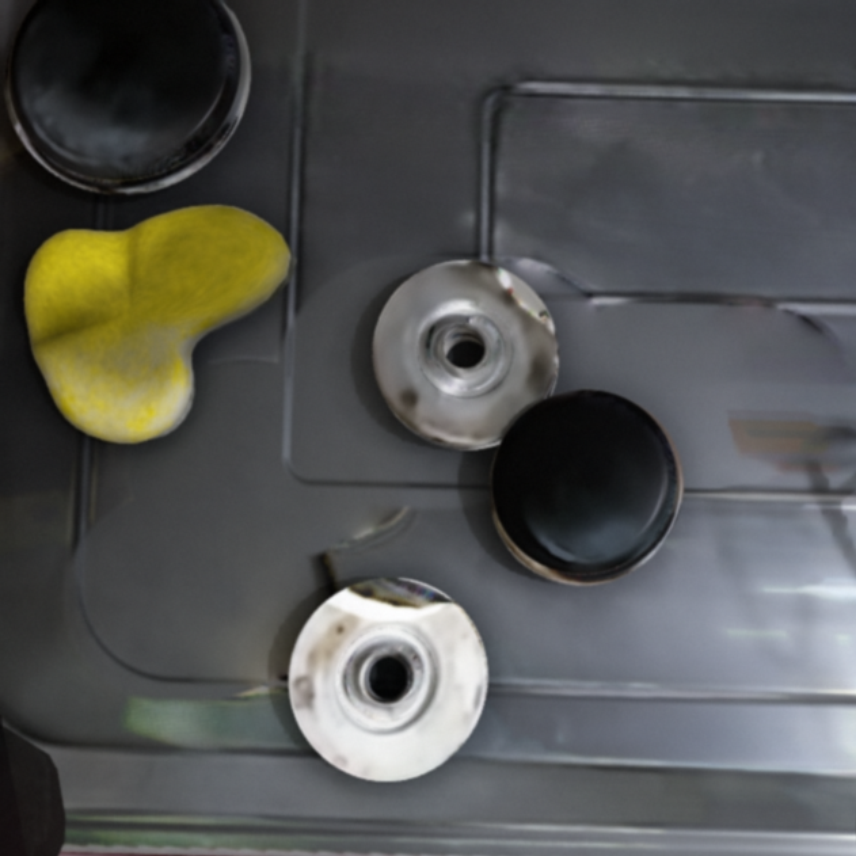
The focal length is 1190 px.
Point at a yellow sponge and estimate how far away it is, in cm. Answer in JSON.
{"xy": [79, 314], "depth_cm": 43.2}
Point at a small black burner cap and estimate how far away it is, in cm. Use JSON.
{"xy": [597, 480], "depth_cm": 41.2}
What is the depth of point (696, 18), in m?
0.461
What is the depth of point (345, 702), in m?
0.411
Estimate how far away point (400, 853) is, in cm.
41.6
